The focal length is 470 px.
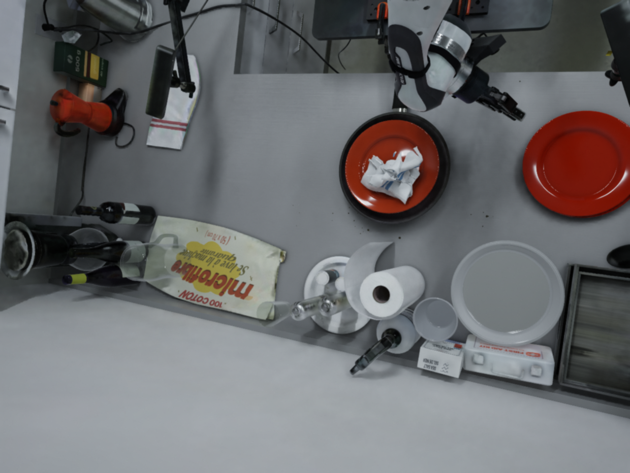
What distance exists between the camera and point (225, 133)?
61.73 inches

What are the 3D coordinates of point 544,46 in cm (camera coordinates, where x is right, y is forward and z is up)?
(100.6, 203.8, 83.3)

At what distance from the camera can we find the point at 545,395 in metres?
1.106

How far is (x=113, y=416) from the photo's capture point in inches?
29.79

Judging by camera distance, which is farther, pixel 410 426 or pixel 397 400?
pixel 397 400

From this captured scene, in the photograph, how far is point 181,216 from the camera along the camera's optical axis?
1.633m

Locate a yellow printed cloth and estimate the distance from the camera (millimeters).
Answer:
(215, 283), 1570 millimeters

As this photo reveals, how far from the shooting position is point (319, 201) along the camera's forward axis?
1436mm

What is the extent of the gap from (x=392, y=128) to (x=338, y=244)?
373 millimetres

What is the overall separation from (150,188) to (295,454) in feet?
4.070

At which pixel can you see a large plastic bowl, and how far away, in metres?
(524, 310), 1.196 metres

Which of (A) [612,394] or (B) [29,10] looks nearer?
(A) [612,394]

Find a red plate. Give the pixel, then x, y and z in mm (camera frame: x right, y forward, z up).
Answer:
[580,168], at (661, 1158, 170)

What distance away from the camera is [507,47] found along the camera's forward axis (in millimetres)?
2094

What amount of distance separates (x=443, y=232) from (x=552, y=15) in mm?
1380

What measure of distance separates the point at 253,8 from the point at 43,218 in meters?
1.017

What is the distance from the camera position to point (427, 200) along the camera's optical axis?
1.301 meters

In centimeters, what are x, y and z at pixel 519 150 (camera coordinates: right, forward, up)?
(53.6, 122.3, 22.6)

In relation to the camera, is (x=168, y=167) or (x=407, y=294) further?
(x=168, y=167)

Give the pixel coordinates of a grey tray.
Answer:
(611,272)

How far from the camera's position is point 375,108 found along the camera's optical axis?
4.498 ft
